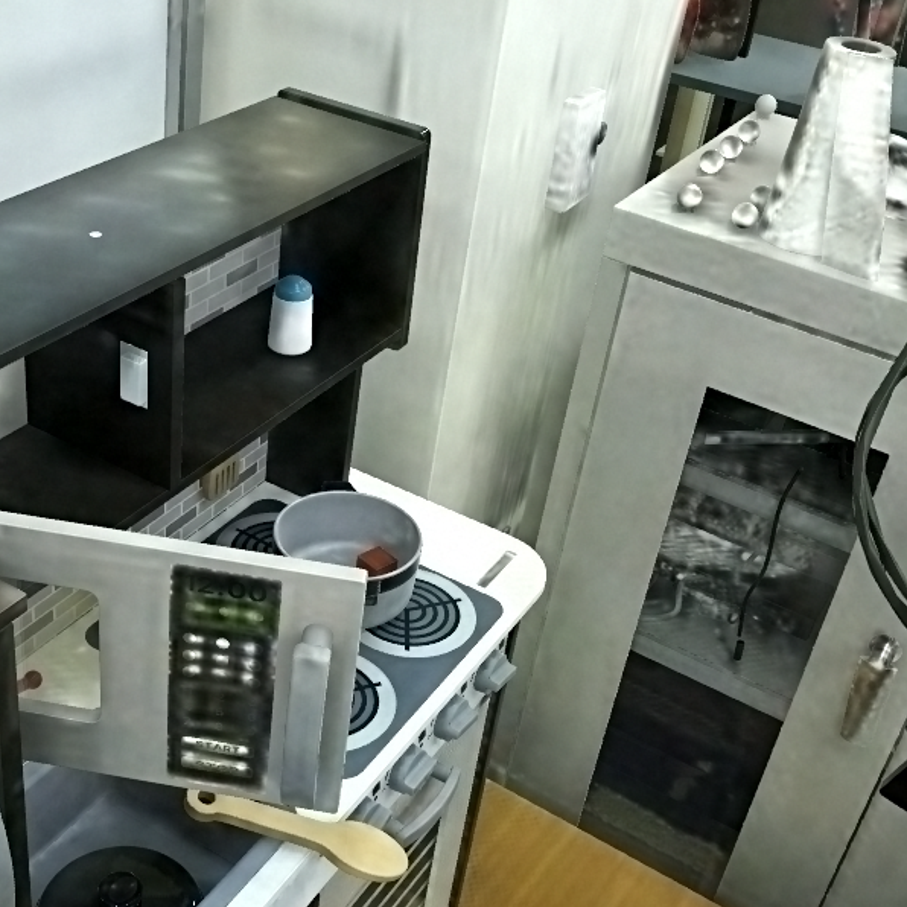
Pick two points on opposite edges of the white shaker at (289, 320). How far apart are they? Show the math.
Actual span ≈ 6.2 cm
Endpoints: (289, 275), (289, 354)
Span in the image = 354 - 275 = 79 px
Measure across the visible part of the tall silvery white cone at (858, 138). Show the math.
Actual span ≈ 19.9 cm
Endpoints: (816, 255), (892, 48)
Span in the image = √((892 - 816)² + (255 - 48)²) = 221 px
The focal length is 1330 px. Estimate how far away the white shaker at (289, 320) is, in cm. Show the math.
Depth = focal length × actual span / span in the image = 1330 × 6.2 / 79 = 104.4 cm
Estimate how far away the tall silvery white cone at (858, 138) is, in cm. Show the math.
Depth = focal length × actual span / span in the image = 1330 × 19.9 / 221 = 119.8 cm
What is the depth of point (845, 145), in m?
1.242
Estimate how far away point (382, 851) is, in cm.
90.4
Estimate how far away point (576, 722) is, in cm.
168.9
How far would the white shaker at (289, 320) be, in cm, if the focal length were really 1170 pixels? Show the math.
Depth = focal length × actual span / span in the image = 1170 × 6.2 / 79 = 91.8 cm
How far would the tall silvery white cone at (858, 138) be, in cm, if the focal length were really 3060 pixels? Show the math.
Depth = focal length × actual span / span in the image = 3060 × 19.9 / 221 = 275.5 cm
